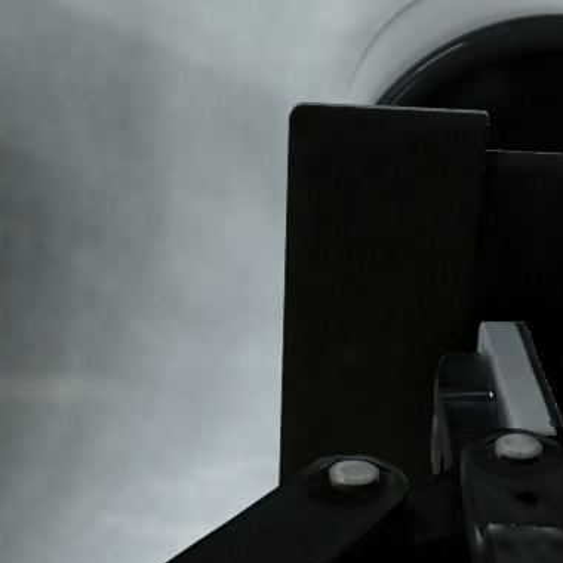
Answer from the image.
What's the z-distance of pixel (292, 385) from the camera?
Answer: 173 mm
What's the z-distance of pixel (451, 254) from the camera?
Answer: 164 mm
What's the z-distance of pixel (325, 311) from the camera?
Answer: 169 mm
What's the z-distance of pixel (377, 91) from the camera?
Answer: 216 mm
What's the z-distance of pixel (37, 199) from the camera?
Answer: 319 mm
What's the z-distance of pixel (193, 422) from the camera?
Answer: 339 mm
